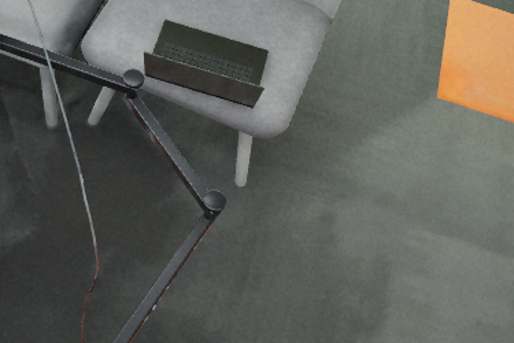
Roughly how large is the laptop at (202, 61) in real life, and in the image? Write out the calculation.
Real size ~ 33.9 cm
Edges: (155, 47), (261, 79)
Size in pixels = sqrt((261 - 155)**2 + (79 - 47)**2) = 111 px
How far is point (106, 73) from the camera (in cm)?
133.9
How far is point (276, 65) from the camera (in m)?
2.446
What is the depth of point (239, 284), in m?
2.498
